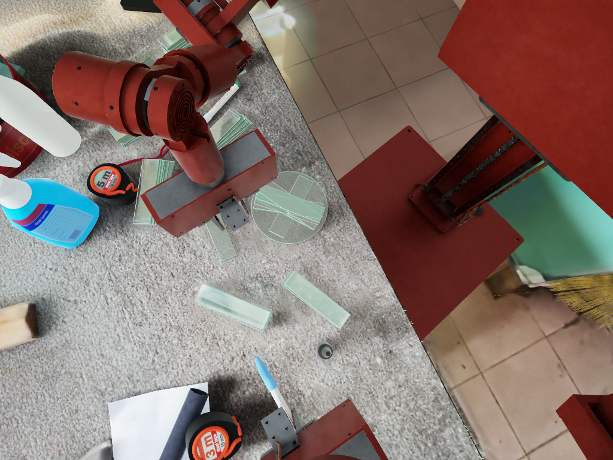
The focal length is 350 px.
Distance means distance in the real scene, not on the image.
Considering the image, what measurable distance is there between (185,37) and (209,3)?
5.5 cm

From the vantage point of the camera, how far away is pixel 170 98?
27.3 centimetres

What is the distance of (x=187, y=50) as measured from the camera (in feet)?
1.198

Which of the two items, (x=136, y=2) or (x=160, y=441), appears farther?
(x=136, y=2)

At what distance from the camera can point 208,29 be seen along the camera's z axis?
0.473m

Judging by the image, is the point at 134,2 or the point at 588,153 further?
the point at 134,2

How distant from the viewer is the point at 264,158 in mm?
434

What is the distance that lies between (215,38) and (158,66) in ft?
0.618

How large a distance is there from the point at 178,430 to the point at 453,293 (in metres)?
0.906

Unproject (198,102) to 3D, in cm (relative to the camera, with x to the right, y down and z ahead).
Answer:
(-11.9, -14.0, 39.0)

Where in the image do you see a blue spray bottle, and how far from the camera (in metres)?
(54, 209), 0.526 metres

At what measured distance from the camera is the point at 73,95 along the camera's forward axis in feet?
0.910

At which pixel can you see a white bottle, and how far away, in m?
(48, 127), 0.586 m

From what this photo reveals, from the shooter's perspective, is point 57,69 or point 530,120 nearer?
point 57,69

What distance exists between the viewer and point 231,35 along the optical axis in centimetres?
48.6

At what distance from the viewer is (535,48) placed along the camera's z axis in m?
0.355

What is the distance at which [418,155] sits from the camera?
1.261 meters

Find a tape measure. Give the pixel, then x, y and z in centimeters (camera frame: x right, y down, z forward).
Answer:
(209, 431), at (-13.7, 28.6, 50.4)

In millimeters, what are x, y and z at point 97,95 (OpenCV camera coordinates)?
(-162, -104, 275)

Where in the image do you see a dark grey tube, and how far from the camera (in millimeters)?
(191, 402), 535 millimeters

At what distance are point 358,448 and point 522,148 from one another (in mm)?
755
